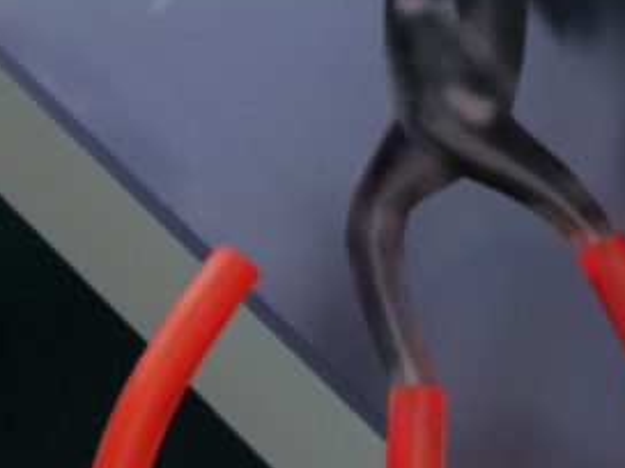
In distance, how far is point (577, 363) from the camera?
21.6 centimetres

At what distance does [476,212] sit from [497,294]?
0.053ft

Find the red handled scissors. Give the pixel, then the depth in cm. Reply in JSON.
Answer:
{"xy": [453, 125], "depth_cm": 13.0}

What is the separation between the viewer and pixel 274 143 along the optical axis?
8.93 inches

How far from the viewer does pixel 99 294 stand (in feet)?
2.957

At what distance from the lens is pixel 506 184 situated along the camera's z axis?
0.129m

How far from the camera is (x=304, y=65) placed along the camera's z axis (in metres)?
0.232

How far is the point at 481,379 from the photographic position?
215 millimetres

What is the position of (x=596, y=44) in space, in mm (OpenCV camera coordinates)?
(53, -36, 235)

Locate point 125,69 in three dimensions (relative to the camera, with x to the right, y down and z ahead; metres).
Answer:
(-0.036, -0.032, 0.230)

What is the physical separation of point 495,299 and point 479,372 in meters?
0.014

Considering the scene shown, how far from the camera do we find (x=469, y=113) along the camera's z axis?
0.131m

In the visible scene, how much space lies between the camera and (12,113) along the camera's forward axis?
1.816ft
